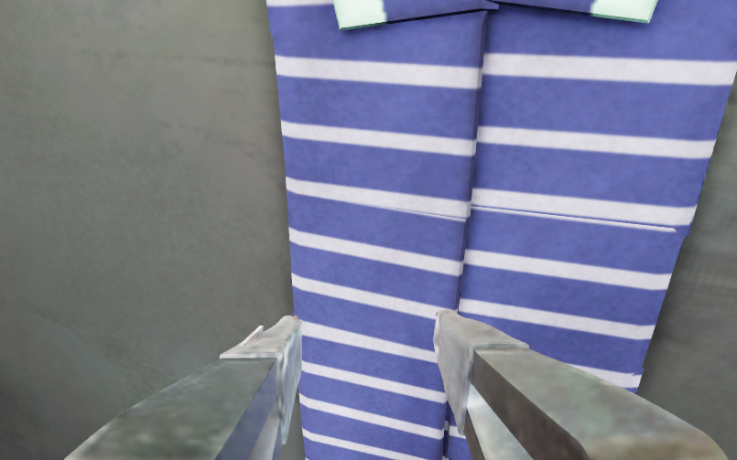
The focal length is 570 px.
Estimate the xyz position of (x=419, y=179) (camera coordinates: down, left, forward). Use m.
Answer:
(-0.020, -0.021, 0.229)

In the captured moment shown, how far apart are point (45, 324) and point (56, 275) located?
0.046 m

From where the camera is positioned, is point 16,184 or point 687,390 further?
point 16,184

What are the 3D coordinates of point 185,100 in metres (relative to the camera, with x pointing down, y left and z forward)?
(-0.058, 0.082, 0.255)

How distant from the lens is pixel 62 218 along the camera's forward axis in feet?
1.016

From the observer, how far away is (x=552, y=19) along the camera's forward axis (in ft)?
0.633

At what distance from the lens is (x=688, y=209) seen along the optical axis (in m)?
0.211

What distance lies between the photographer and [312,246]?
262 mm

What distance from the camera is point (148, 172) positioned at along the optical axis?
279 mm

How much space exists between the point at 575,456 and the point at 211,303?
25.9 centimetres

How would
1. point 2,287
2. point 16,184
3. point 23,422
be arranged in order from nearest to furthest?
point 16,184 < point 2,287 < point 23,422

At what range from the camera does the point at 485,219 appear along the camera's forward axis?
0.233 m

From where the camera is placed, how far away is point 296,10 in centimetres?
21.4

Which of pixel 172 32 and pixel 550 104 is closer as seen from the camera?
pixel 550 104

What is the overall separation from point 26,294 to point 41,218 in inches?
2.58

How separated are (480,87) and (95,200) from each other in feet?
0.681

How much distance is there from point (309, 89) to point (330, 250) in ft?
0.240

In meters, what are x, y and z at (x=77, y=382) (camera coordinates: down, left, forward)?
(0.103, 0.196, 0.378)

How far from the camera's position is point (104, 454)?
7.5cm

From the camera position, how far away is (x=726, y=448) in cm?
26.4

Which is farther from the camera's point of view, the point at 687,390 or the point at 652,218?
the point at 687,390

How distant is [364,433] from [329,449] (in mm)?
30

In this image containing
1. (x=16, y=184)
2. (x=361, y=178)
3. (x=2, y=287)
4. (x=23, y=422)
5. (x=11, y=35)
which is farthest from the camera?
(x=23, y=422)
